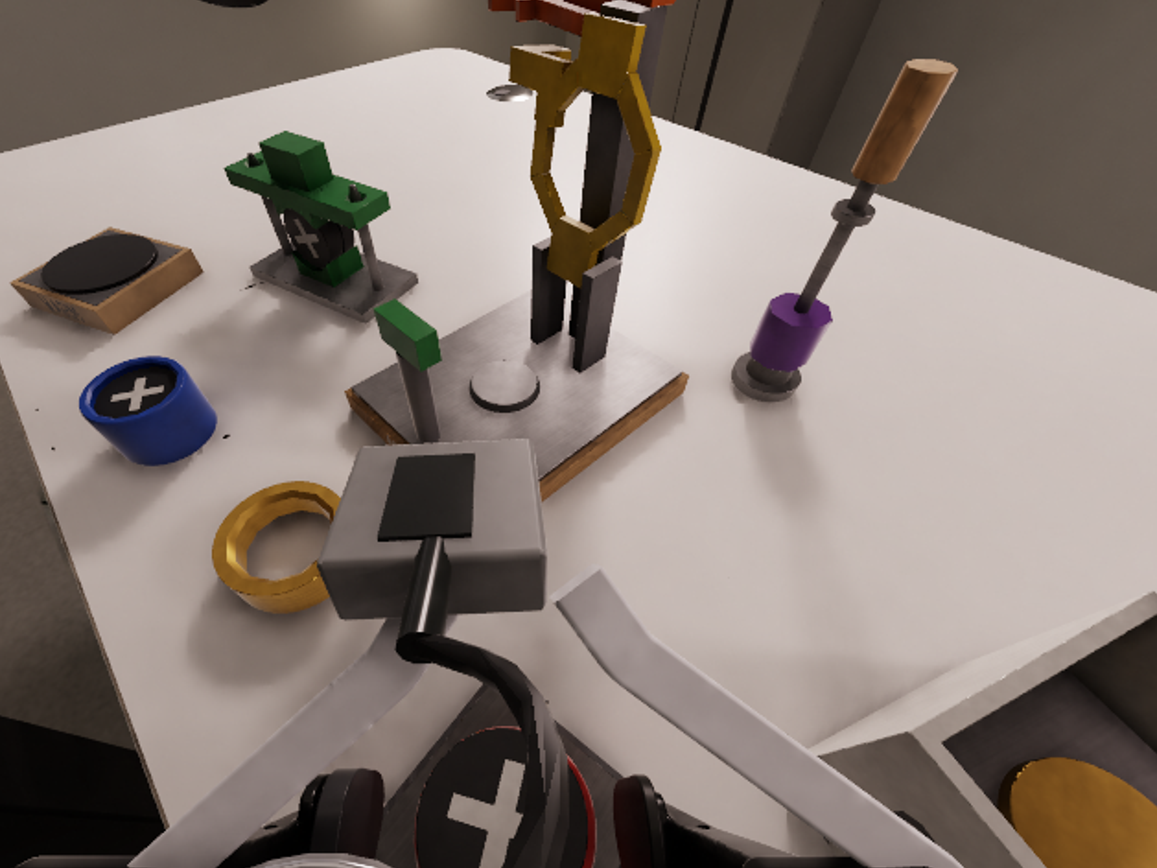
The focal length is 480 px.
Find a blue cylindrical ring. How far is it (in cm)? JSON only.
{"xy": [175, 411], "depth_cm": 29.8}
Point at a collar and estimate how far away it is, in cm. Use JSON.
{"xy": [290, 596], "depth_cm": 24.3}
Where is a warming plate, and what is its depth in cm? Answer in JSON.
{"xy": [122, 286], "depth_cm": 39.3}
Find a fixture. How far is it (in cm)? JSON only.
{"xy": [503, 367], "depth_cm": 32.8}
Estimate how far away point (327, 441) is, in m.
0.33
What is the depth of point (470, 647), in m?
0.04
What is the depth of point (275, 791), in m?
0.07
